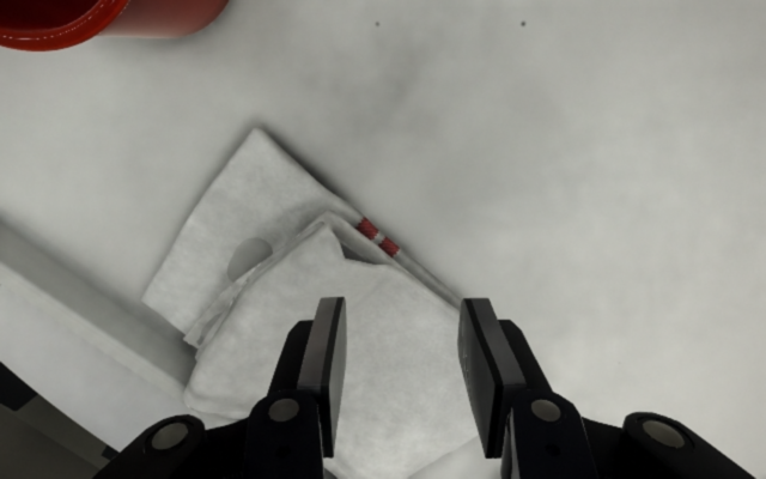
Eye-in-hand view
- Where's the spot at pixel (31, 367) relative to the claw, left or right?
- Confirmed: left.
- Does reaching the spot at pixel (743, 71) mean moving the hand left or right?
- Hmm, right.
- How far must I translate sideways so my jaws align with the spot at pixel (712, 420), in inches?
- It's 8in to the right.
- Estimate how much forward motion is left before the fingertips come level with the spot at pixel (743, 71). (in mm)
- 94mm more.
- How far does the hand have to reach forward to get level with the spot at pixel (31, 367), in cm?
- 13cm ahead.
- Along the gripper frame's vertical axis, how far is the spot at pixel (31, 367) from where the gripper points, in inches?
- You'd move 5in down.
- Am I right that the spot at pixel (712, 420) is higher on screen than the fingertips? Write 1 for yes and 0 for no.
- 0.
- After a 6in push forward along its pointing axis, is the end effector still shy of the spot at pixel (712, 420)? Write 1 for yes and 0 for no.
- 0
